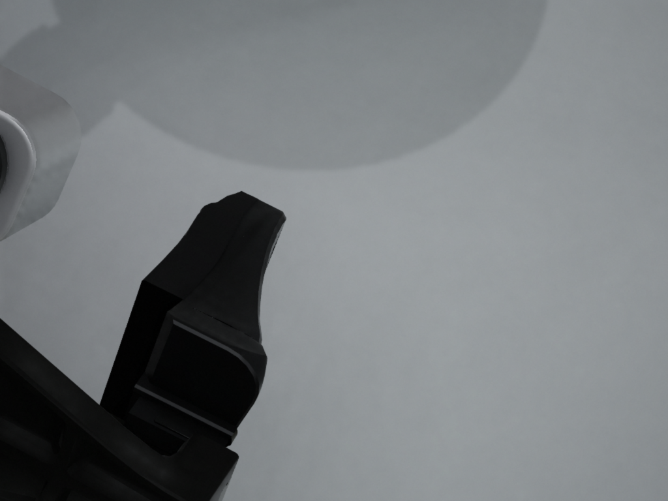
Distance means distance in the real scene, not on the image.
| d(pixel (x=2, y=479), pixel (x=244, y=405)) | 0.051 m. |
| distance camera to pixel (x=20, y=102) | 0.442 m. |
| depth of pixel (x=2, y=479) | 0.518 m. |
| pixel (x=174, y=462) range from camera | 0.502 m. |
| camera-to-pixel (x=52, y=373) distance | 0.498 m. |
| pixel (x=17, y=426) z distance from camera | 0.507 m. |
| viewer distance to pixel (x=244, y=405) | 0.510 m. |
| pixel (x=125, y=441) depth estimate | 0.499 m. |
